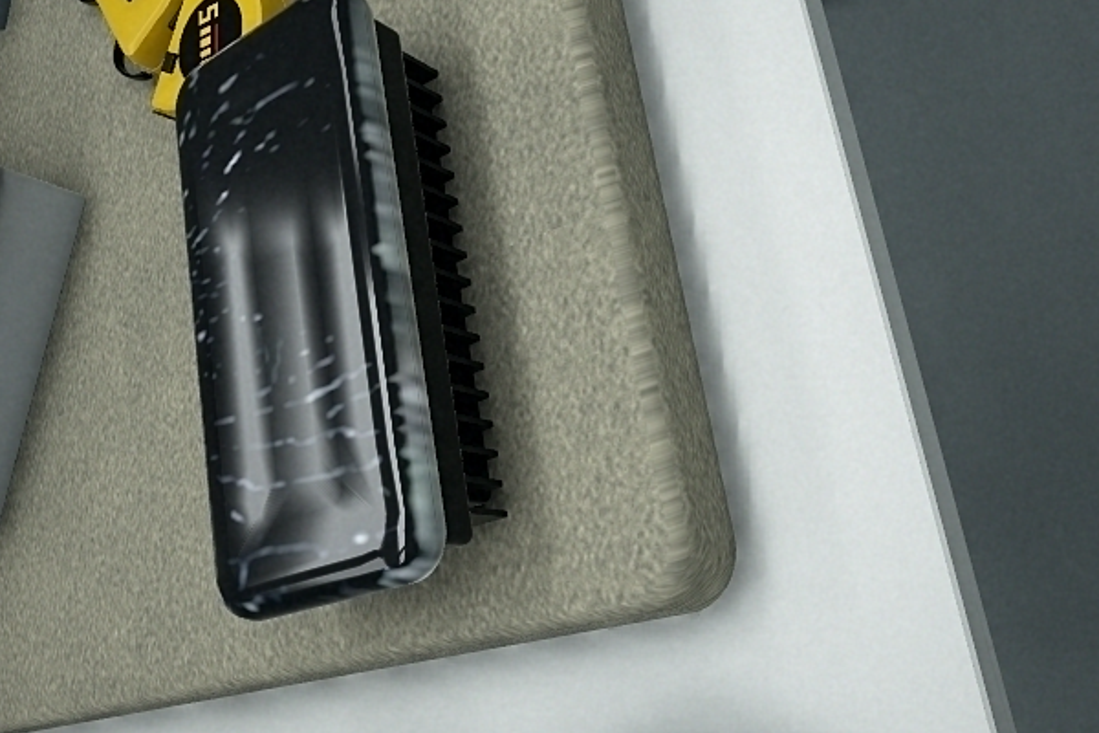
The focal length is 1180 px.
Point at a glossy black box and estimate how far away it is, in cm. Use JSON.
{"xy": [350, 237], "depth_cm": 39.7}
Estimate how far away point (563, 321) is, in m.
0.414
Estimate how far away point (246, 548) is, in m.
0.410
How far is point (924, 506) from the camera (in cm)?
37.7
